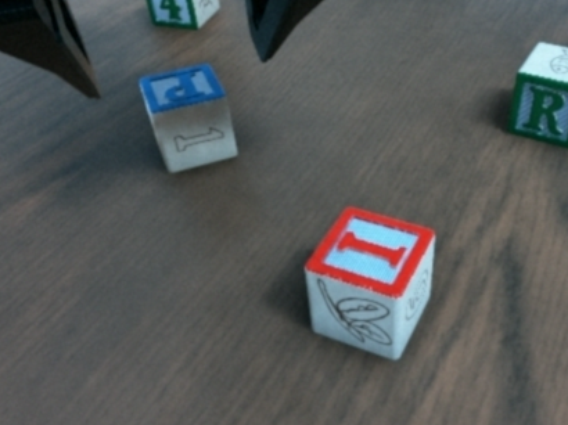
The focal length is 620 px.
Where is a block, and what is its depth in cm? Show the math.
Location: (556, 119)
Opposite edges: (541, 142), (566, 48)
Apparent span = √((566 − 541)² + (142 − 48)²) = 97 px
True span ≈ 4.1 cm
Depth = focal length × true span / apparent span = 620 × 4.1 / 97 = 26.2 cm
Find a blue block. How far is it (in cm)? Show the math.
Location: (176, 100)
Opposite edges: (177, 70), (202, 164)
Apparent span = √((202 − 177)² + (164 − 70)²) = 97 px
True span ≈ 4.1 cm
Depth = focal length × true span / apparent span = 620 × 4.1 / 97 = 26.2 cm
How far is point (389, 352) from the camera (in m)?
0.189
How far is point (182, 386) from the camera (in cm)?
18.8
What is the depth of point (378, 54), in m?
0.335
